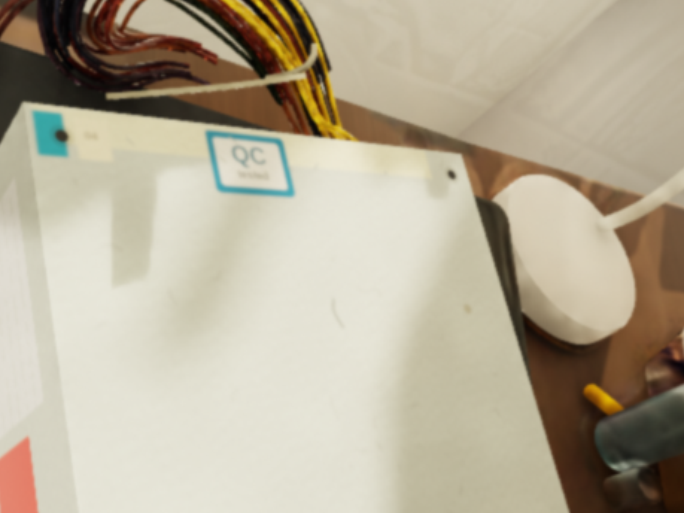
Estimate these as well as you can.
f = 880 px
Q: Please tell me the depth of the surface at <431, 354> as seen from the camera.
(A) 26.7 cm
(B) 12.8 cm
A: (A) 26.7 cm
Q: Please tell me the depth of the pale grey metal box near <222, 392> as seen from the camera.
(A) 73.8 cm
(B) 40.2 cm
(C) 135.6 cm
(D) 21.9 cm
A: (D) 21.9 cm
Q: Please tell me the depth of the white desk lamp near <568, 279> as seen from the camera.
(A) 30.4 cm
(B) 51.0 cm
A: (B) 51.0 cm
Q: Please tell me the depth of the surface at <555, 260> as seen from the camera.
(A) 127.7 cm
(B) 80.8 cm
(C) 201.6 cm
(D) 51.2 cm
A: (D) 51.2 cm
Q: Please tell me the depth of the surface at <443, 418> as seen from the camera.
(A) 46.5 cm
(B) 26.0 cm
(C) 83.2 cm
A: (B) 26.0 cm
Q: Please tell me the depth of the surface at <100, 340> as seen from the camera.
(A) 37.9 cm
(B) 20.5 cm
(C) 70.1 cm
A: (B) 20.5 cm
